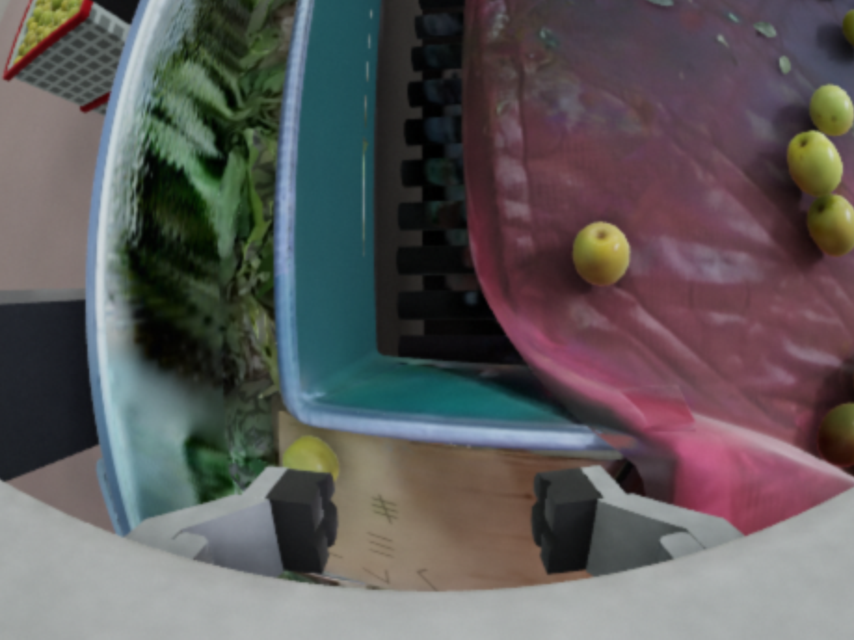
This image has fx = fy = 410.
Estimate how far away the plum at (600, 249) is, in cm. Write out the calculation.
Real span ≈ 3.0 cm
Edges: (600, 221), (600, 286)
Apparent span = 286 - 221 = 65 px
Distance = focal length · real span / apparent span = 410 · 3.0 / 65 = 18.9 cm
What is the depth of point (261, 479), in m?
0.072
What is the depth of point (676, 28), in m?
0.199
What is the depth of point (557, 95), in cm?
21.0
